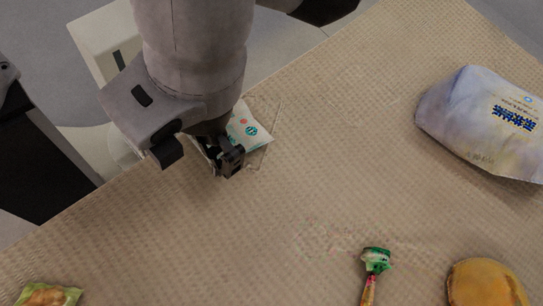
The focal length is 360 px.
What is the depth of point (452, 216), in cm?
53.5
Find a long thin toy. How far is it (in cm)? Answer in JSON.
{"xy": [378, 257], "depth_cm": 45.6}
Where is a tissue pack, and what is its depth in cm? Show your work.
Location: (499, 145)
Edges: (470, 161), (513, 82)
Span in pixels = sqrt((513 - 470)^2 + (161 - 82)^2) = 90 px
Physical span: about 13.6 cm
Distance = focal length * physical span / span in pixels = 360 * 13.6 / 90 = 54.4 cm
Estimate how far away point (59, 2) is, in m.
1.412
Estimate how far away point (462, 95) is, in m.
0.522
